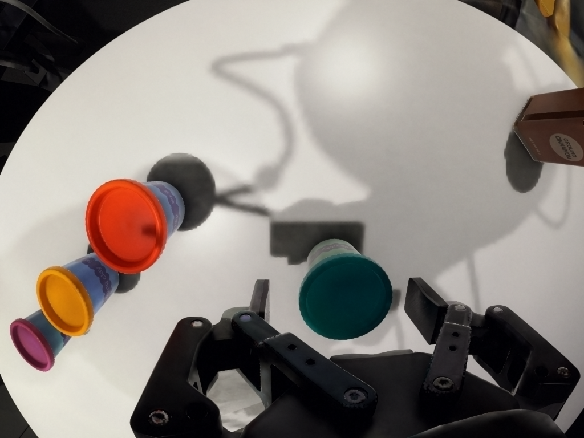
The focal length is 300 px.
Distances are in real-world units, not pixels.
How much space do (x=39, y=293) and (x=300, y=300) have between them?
17.9cm

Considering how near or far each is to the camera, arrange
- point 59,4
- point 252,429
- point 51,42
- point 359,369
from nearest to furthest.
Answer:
point 252,429 < point 359,369 < point 51,42 < point 59,4

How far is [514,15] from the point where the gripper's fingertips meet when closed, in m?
0.76

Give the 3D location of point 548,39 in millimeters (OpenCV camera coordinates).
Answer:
(637, -447, 450)

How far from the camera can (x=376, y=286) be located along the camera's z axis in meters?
0.16

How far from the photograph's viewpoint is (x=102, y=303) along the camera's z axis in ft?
0.59

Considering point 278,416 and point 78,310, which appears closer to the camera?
point 278,416

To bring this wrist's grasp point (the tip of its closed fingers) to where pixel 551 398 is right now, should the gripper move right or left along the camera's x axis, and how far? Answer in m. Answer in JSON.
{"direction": "right", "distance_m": 0.059}

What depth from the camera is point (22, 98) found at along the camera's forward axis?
0.884ft

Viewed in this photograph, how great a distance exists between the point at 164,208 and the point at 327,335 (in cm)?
11.4

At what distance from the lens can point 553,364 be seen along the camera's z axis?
0.217ft

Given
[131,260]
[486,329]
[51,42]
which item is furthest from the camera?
[51,42]

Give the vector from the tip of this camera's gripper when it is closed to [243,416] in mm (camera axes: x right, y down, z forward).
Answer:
(-66, 122, 37)

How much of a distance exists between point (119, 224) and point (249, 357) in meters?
0.10

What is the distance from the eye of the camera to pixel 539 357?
72 mm

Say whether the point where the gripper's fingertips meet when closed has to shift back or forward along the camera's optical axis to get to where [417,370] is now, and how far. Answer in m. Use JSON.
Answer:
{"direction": "back", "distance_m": 0.087}

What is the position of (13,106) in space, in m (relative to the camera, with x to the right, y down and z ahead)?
(-0.376, -0.151, 0.258)

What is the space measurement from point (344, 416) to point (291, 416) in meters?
0.01

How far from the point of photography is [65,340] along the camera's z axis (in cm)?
19.5

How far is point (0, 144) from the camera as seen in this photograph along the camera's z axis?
2.741 feet

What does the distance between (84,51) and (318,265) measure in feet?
3.87

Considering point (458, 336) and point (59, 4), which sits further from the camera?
point (59, 4)

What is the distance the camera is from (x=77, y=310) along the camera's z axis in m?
0.16

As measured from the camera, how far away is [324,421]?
0.209 ft

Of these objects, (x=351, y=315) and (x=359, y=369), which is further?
(x=351, y=315)

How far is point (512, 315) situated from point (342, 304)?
0.294 ft

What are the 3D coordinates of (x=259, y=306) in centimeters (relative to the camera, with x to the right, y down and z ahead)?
(-1.4, 3.8, 12.5)
